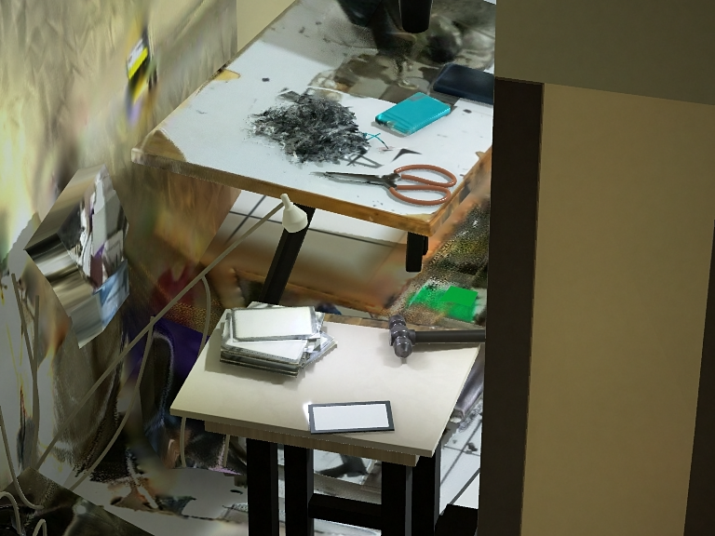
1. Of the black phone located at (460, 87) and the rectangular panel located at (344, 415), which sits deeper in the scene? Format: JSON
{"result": "black phone"}
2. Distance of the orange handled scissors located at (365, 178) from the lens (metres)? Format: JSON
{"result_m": 3.87}
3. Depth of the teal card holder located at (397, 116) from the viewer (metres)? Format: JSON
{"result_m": 4.01}
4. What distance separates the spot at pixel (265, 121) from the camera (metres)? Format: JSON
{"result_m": 4.02}
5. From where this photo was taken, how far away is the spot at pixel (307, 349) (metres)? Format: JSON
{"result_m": 3.65}
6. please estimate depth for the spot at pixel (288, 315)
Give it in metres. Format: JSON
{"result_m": 3.71}
